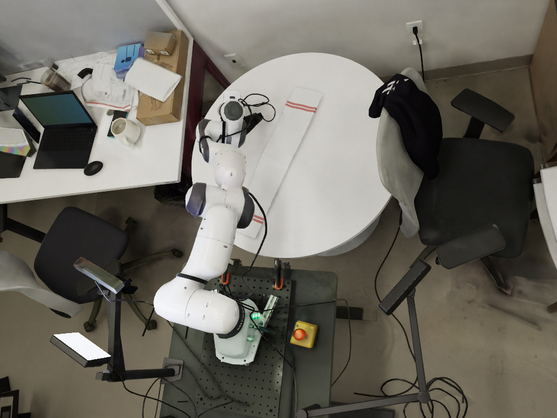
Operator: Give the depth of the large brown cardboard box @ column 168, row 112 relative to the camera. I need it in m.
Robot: Somewhere near 2.07 m.
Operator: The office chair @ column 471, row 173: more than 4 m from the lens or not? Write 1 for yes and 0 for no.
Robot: 0
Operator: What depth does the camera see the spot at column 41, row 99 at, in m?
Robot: 2.20 m or so.
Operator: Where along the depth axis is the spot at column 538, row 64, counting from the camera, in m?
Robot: Around 2.28 m.
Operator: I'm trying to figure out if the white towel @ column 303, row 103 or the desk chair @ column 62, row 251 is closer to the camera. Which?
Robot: Going with the white towel.
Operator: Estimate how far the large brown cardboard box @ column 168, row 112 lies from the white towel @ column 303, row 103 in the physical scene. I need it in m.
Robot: Straight line: 0.61 m.
